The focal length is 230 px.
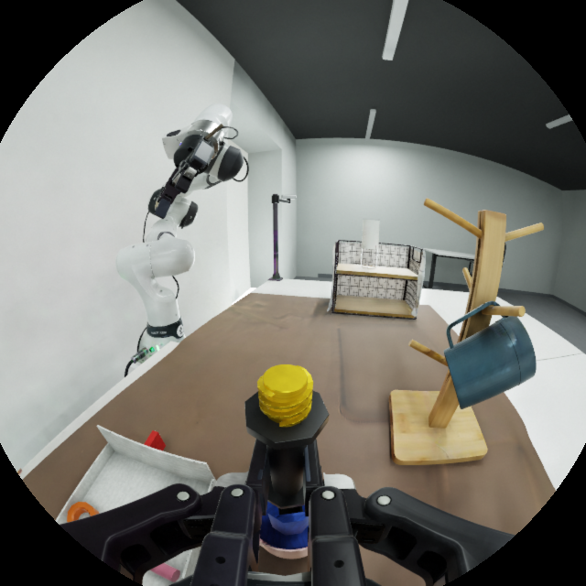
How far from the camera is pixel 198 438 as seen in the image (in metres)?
0.282

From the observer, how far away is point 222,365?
47.3cm

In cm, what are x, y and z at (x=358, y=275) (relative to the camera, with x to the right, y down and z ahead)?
(21.8, -5.9, 73.3)

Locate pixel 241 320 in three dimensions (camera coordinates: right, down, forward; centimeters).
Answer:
(-16.5, 8.9, 70.9)

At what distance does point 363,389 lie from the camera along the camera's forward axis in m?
0.397

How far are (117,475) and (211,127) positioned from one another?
624mm

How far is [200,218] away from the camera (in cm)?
143.6

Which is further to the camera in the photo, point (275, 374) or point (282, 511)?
point (282, 511)

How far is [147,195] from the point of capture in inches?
36.95

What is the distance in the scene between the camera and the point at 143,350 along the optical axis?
604 millimetres

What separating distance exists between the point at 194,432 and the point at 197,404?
0.069m

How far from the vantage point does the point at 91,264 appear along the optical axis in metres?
0.677

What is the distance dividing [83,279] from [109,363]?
1.326 ft

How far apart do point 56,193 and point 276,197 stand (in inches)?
41.21

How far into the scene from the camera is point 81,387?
59.9 centimetres

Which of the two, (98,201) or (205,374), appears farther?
(98,201)

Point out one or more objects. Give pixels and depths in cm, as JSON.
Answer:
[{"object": "wooden mug tree", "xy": [413, 413], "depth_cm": 30.6}, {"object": "wooden shelf", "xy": [374, 294], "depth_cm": 91.5}, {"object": "dark blue mug", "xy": [493, 356], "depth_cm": 15.5}]

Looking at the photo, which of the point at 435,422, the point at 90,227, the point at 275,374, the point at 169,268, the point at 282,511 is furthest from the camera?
the point at 90,227
